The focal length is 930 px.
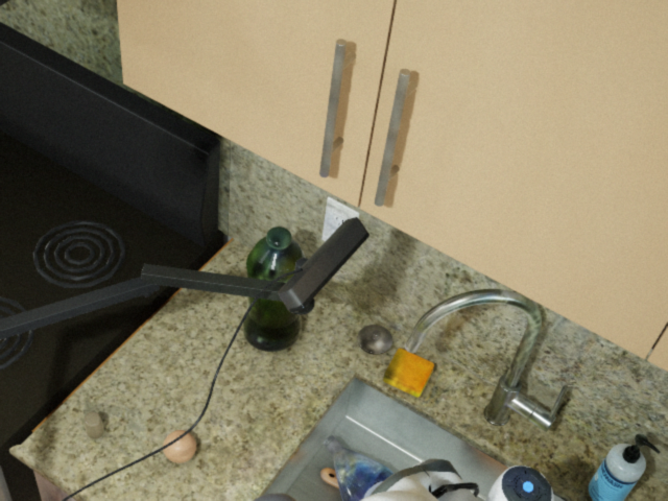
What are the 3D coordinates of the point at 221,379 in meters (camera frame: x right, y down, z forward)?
(-0.206, 0.237, 1.711)

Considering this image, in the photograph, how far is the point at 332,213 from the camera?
170.7 cm

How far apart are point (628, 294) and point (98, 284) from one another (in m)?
1.10

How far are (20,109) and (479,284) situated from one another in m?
1.02

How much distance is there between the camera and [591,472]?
166.2cm

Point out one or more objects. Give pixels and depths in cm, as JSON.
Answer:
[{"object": "water faucet", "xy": [526, 407], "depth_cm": 163.9}, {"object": "orange sponge", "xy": [413, 367], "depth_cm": 173.9}, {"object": "blue soap bottle", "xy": [617, 486], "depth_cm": 155.4}, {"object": "round metallic cap", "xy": [370, 341], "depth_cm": 178.7}, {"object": "faucet handle", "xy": [544, 421], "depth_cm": 162.6}]

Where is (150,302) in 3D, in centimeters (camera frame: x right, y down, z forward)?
(-35.4, 10.0, 179.8)

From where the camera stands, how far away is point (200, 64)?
1204 millimetres

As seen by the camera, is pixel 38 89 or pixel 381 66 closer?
pixel 381 66

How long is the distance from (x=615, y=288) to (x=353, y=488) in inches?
32.07

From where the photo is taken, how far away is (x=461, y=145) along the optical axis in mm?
1043

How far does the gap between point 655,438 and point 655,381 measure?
14.1 cm

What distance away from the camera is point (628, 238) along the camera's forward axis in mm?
993

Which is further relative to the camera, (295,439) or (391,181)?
(295,439)

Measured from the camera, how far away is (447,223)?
1.13 m

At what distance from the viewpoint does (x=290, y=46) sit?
3.597 feet

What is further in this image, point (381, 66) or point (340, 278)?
point (340, 278)

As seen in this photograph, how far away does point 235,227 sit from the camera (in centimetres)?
191.4
